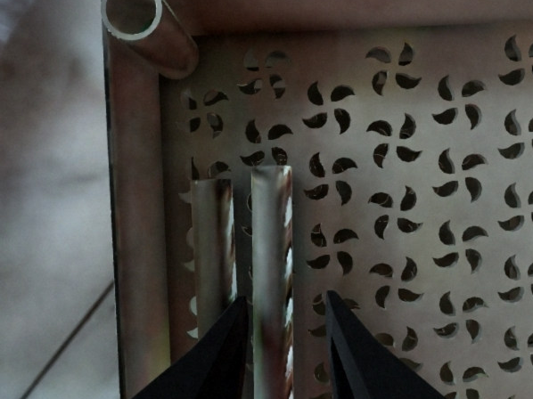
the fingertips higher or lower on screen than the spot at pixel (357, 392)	higher
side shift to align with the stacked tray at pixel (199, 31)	left 0.03 m
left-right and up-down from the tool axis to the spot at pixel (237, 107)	left 0.02 m, then up 0.07 m
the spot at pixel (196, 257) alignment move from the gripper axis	left 0.03 m, then up 0.02 m
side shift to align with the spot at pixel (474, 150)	right 0.07 m
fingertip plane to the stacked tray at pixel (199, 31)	0.05 m
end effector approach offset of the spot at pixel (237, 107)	0.04 m
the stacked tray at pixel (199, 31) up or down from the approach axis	up
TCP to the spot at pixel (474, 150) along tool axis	0.03 m
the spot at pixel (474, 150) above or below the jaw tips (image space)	above
